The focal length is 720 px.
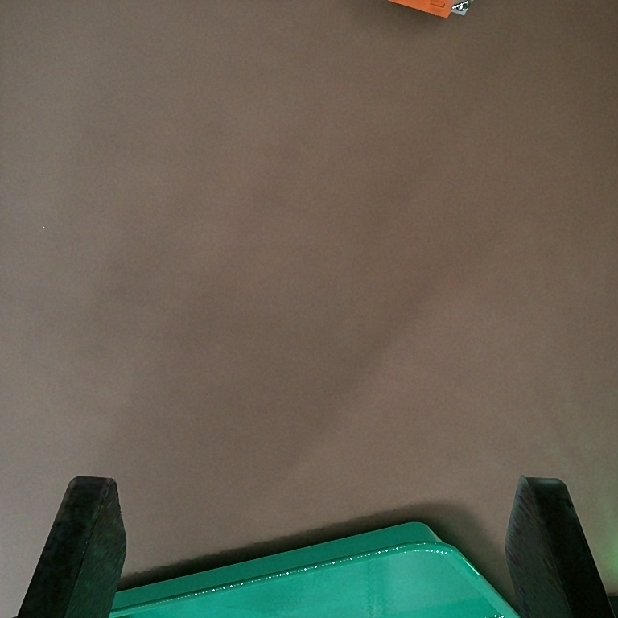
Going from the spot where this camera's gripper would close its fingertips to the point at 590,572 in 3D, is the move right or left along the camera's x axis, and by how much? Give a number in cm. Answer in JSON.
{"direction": "right", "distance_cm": 4.0}

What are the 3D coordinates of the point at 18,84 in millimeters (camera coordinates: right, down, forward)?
(-103, -80, 254)

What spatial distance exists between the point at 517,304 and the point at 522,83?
0.392 ft

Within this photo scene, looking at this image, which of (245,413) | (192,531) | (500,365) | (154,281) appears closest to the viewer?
(154,281)

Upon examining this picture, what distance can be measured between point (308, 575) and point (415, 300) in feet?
1.066

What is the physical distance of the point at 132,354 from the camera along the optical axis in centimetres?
36.9

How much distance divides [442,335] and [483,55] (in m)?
0.150

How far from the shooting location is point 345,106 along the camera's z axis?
262mm

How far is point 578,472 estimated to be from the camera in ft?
1.522

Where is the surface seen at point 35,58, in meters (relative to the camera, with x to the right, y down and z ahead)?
(-0.094, -0.086, 0.247)

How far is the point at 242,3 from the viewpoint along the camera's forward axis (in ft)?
0.767

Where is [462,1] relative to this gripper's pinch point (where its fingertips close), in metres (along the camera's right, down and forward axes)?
(0.041, -0.122, 0.066)

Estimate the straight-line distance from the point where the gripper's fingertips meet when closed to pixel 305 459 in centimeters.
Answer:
31.5

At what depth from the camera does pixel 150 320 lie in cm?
34.9

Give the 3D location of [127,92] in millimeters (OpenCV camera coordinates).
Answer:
(-65, -77, 257)

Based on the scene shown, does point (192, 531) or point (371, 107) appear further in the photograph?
point (192, 531)

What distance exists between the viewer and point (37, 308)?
0.342 metres

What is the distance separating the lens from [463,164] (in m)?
0.282

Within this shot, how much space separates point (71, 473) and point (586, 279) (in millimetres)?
329

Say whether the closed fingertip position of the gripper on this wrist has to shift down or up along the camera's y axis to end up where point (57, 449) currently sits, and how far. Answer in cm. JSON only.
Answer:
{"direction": "down", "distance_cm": 5.1}

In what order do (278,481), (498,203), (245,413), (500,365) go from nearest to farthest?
(498,203)
(500,365)
(245,413)
(278,481)

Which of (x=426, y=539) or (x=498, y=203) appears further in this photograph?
(x=426, y=539)

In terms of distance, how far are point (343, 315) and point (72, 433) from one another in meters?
0.187

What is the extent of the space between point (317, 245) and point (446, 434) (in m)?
0.172

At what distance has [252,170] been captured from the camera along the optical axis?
0.283 m

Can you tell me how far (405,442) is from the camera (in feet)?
1.427

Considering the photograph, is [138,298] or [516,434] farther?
[516,434]
